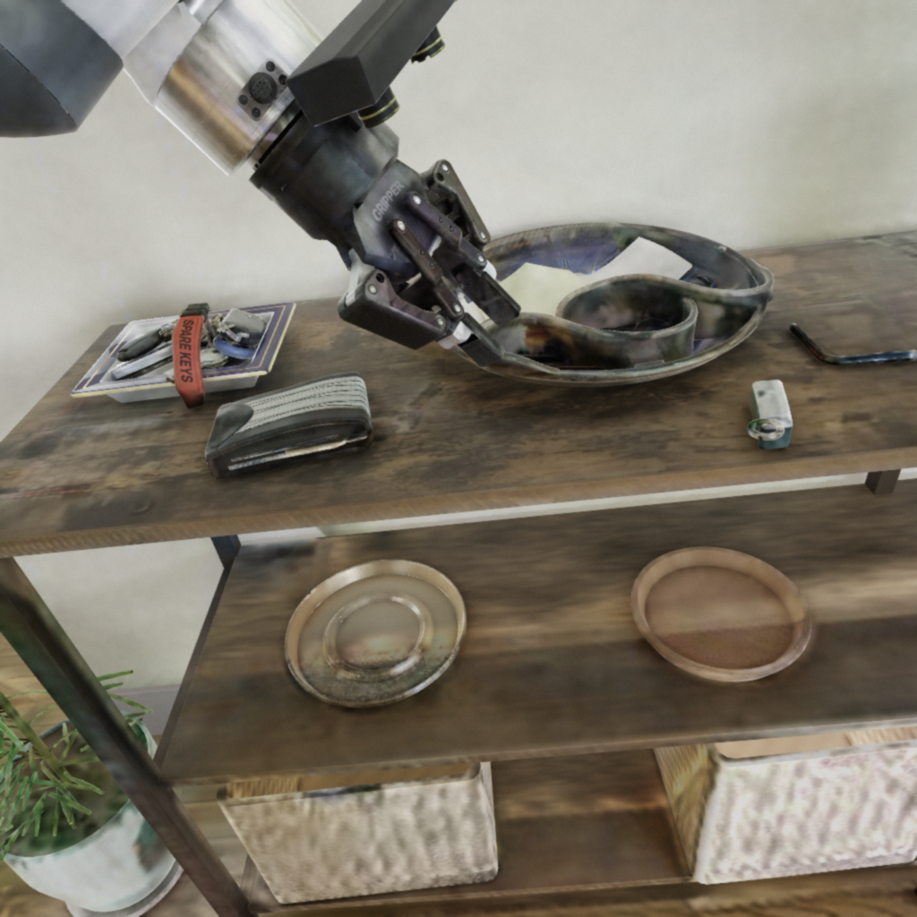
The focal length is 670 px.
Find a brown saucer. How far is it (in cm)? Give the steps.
Location: (767, 629)
Edges: (633, 614), (810, 614)
Span in pixels = 810 - 633 = 177 px
Physical span: about 17.9 cm
Distance = focal length * physical span / span in pixels = 670 * 17.9 / 177 = 67.8 cm
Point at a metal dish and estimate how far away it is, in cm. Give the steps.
Location: (380, 618)
Edges: (287, 663), (463, 604)
Span in pixels = sqrt((463 - 287)^2 + (663 - 604)^2) = 186 px
Physical span: about 20.4 cm
Distance = focal length * physical span / span in pixels = 670 * 20.4 / 186 = 73.5 cm
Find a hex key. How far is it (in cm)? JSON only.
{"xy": [840, 361], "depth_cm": 49.3}
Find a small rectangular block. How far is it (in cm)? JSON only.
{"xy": [767, 424], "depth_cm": 41.5}
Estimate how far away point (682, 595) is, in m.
0.755
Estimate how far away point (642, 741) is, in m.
0.631
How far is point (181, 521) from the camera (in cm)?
43.3
